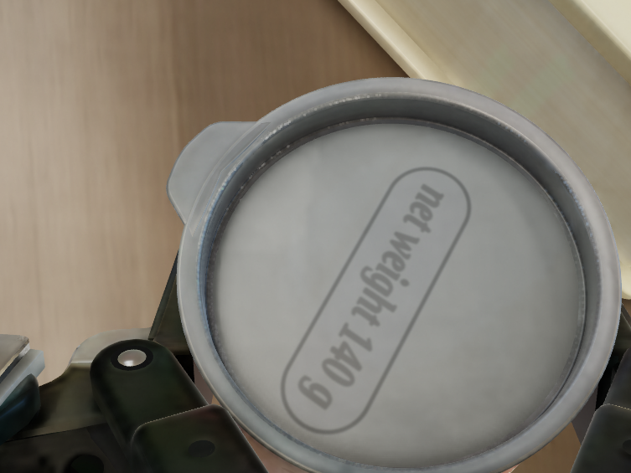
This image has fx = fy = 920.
**camera to the surface at (586,192) distance pls**
roughly 0.140 metres

**The surface at (276,244) closer than the surface at (67,325)? True or false?**
true

**What's the distance from my viewpoint to the surface at (239,156)?**
roughly 0.144 metres

**Now find how far the surface at (483,77) is from the surface at (551,219).**
roughly 0.118 metres

**Using depth, how far is the surface at (239,156) from the surface at (67,325)?**
roughly 0.150 metres

**between the surface at (551,219) and the surface at (483,77) which is further from camera**
the surface at (483,77)

**distance camera the surface at (397,376)**
roughly 0.136 metres

